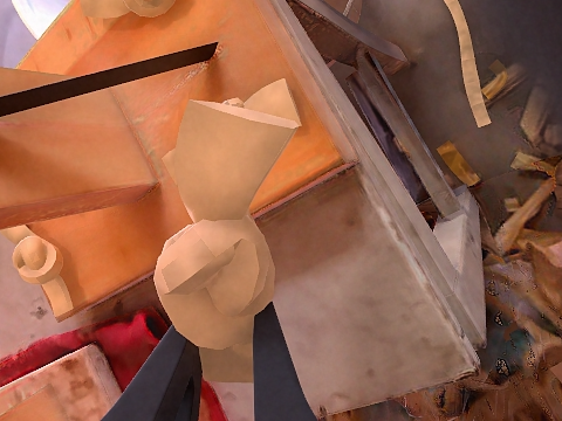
[INFO] far object the cream knot at (218, 267) vs the loose tan knot at (34, 268): The loose tan knot
[INFO] far object pixel (153, 32) vs pixel (310, 19): Pixel (310, 19)
[INFO] far object pixel (186, 303) vs pixel (64, 13): Pixel (64, 13)
[INFO] far object pixel (192, 110) vs pixel (423, 249): Pixel (423, 249)
[INFO] pixel (338, 301) depth: 0.20 metres
